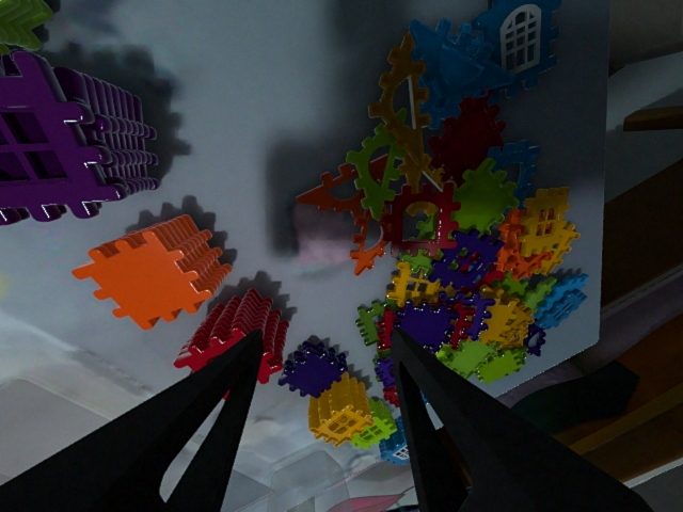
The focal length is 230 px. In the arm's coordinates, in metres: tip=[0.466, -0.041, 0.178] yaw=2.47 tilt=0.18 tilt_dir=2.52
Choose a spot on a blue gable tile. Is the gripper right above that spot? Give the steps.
Blue gable tile: at (424, 33)
Going straight down, the gripper lands at: (313, 261)
Gap right in the picture ≈ 0.063 m
Gap up in the picture ≈ 0.144 m
Picture right, in the arm's axes = (cos(yaw), sin(yaw)) = (cos(2.47), sin(2.47)) = (-0.783, 0.622)
Picture up, in the arm's axes = (-sin(yaw), cos(yaw)) = (-0.622, -0.783)
Move = gap right × picture right + gap up × picture up = 0.063 × (-0.783, 0.622) + 0.144 × (-0.622, -0.783) = (-0.139, -0.074) m
Target = tip + move = (0.466, -0.041) + (-0.139, -0.074) = (0.327, -0.115) m
Length of the move = √((-0.139)² + (-0.074)²) = 0.157 m
Lined up (within 0.02 m)? 0.157 ≥ 0.02, so no
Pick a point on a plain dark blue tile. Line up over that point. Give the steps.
Plain dark blue tile: at (422, 328)
Going straight down, the gripper lands at: (313, 261)
Gap right in the picture ≈ 0.097 m
Gap up in the picture ≈ -0.064 m
Picture right, in the arm's axes = (cos(yaw), sin(yaw)) = (cos(2.47), sin(2.47)) = (-0.783, 0.622)
Picture up, in the arm's axes = (-sin(yaw), cos(yaw)) = (-0.622, -0.783)
Move = gap right × picture right + gap up × picture up = 0.097 × (-0.783, 0.622) + (-0.064) × (-0.622, -0.783) = (-0.036, 0.110) m
Target = tip + move = (0.466, -0.041) + (-0.036, 0.110) = (0.430, 0.069) m
Length of the move = √((-0.036)² + 0.110²) = 0.116 m
Already lined up (within 0.02 m)? 0.116 ≥ 0.02, so no
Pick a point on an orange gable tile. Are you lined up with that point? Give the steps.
Orange gable tile: at (362, 258)
Going straight down, the gripper lands at: (313, 261)
Gap right in the picture ≈ 0.040 m
Gap up in the picture ≈ 0.001 m
Picture right, in the arm's axes = (cos(yaw), sin(yaw)) = (cos(2.47), sin(2.47)) = (-0.783, 0.622)
Picture up, in the arm's axes = (-sin(yaw), cos(yaw)) = (-0.622, -0.783)
Move = gap right × picture right + gap up × picture up = 0.040 × (-0.783, 0.622) + 0.001 × (-0.622, -0.783) = (-0.032, 0.024) m
Target = tip + move = (0.466, -0.041) + (-0.032, 0.024) = (0.434, -0.017) m
Length of the move = √((-0.032)² + 0.024²) = 0.040 m
Lined up (within 0.02 m)? 0.040 ≥ 0.02, so no
